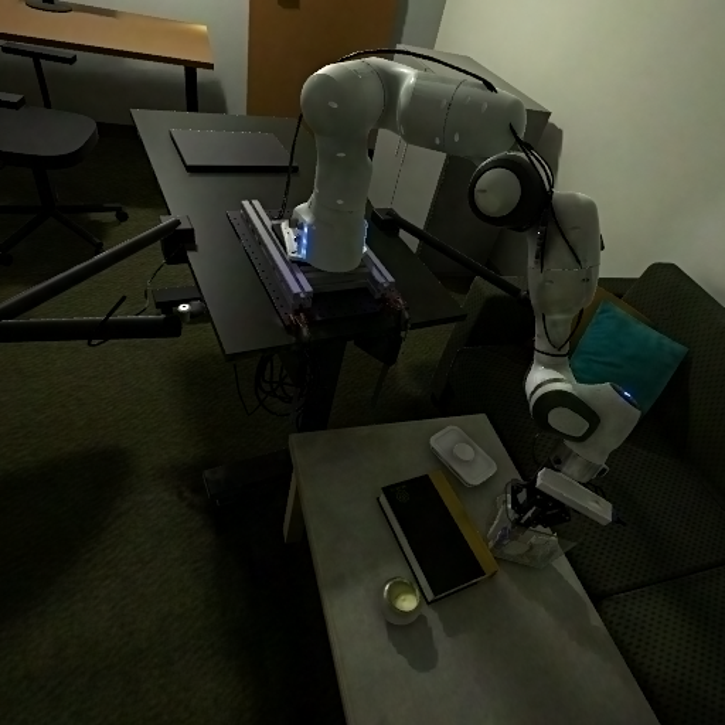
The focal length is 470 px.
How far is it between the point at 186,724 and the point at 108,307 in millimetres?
1528

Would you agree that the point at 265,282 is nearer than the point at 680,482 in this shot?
Yes

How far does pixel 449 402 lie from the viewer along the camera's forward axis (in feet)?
5.943

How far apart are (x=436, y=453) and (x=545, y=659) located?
466 mm

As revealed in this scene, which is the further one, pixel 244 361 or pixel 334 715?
pixel 244 361

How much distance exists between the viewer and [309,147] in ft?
5.461

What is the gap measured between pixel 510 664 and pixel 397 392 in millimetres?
1163

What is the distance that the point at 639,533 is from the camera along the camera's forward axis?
1209 millimetres

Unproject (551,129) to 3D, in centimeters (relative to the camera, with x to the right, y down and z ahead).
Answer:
(89.2, -110.0, 223.4)

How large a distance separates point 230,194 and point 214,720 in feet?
4.294

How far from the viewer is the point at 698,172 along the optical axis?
1.599 metres

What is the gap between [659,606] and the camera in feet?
3.589

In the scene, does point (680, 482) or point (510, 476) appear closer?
point (510, 476)

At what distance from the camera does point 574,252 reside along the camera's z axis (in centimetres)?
71.8

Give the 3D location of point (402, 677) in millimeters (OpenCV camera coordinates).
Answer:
(71, 552, 829)

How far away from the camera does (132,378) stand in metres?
1.734

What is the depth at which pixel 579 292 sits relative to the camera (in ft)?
2.442
